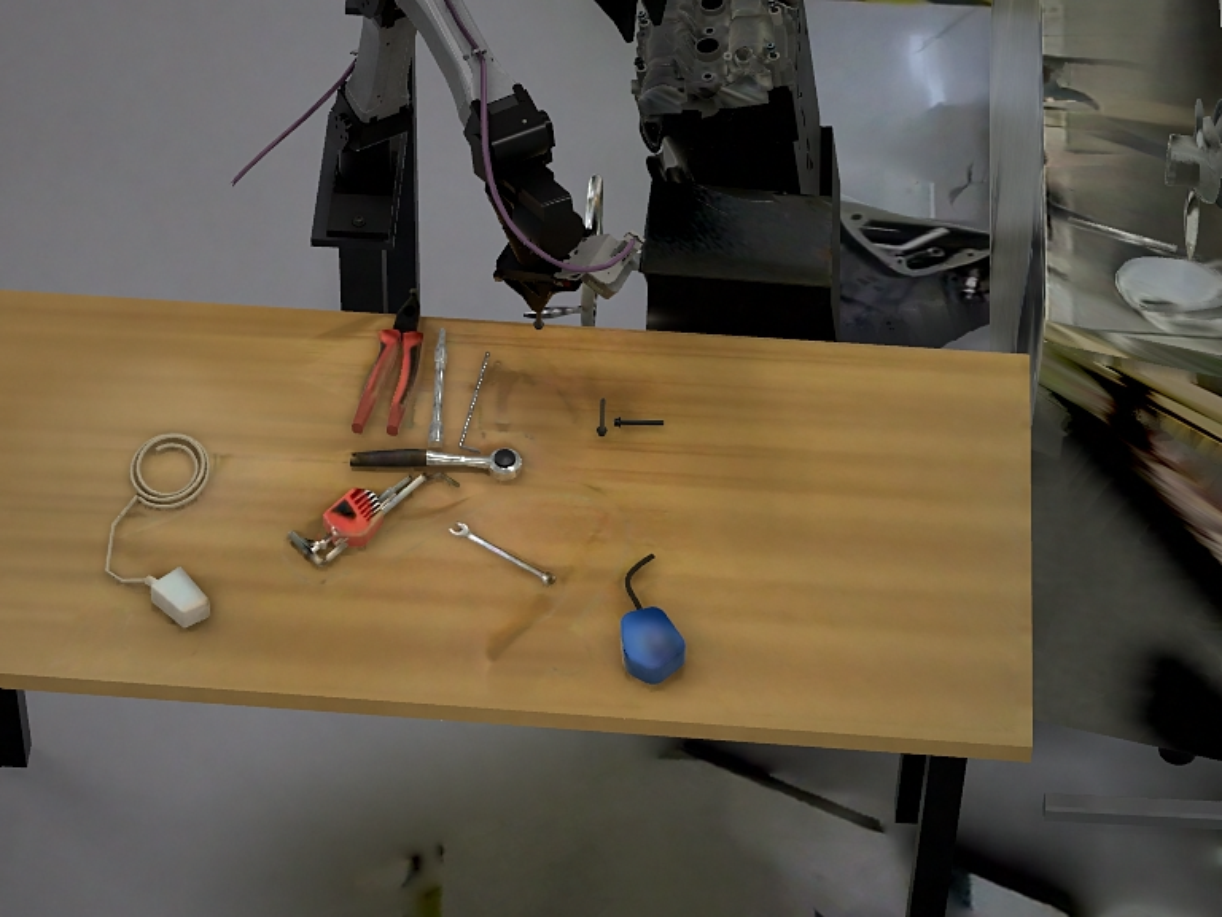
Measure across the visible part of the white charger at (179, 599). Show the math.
True size ≈ 6.4 cm
Endpoints: (161, 578), (198, 621)
Size in the image = √((198 − 161)² + (621 − 578)²) = 57 px
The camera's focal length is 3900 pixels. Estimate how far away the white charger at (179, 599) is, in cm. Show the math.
Depth = focal length × true size ÷ size in the image = 3900 × 6.4 ÷ 57 = 437.9 cm
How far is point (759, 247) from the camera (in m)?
4.496
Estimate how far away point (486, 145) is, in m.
4.159
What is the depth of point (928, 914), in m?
4.412
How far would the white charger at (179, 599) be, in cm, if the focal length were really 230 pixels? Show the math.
Depth = focal length × true size ÷ size in the image = 230 × 6.4 ÷ 57 = 25.8 cm
